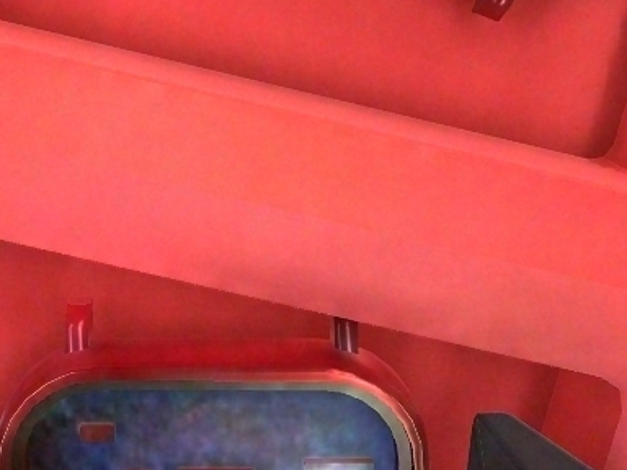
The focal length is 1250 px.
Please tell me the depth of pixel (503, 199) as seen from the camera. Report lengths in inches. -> 3.7
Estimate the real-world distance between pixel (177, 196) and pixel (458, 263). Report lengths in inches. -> 0.9
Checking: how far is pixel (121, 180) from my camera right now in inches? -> 3.6
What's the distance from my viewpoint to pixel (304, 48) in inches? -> 4.2
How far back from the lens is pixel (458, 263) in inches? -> 3.8
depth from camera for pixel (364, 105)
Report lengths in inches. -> 4.2
